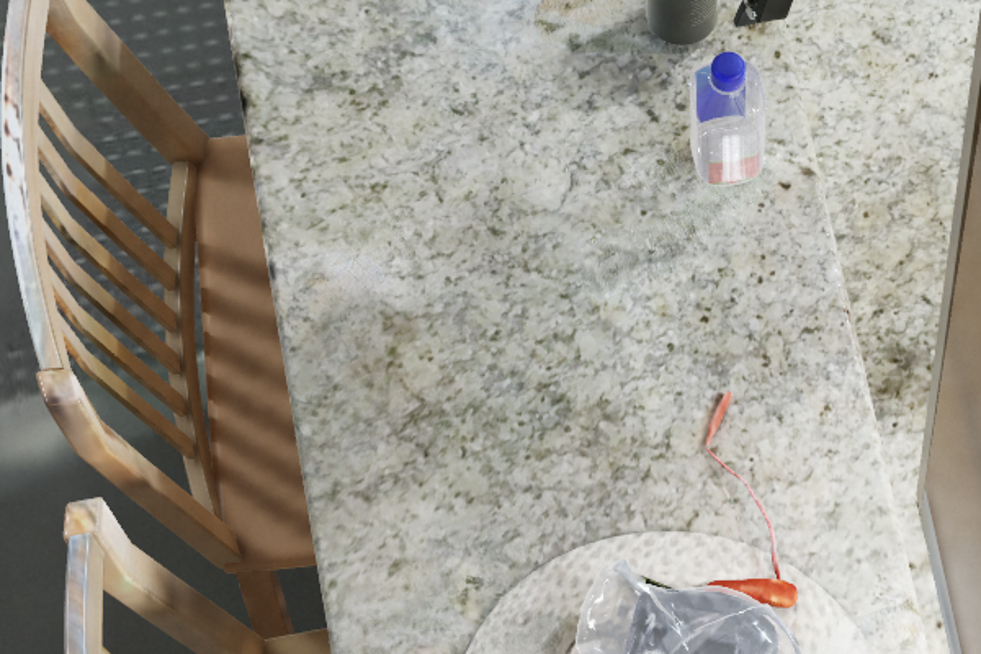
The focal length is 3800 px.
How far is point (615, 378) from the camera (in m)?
3.348
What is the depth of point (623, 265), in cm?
338.6
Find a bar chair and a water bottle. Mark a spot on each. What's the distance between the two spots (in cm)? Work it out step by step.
Bar chair: at (257, 442), depth ≈ 371.2 cm
Water bottle: at (736, 159), depth ≈ 335.0 cm
Offset across the image ≈ 50.1 cm
Depth offset = 371.2 - 335.0 = 36.2 cm
Straight-line distance = √(offset across the image² + depth offset²) = √(50.1² + 36.2²) = 61.8 cm
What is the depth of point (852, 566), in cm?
327.2
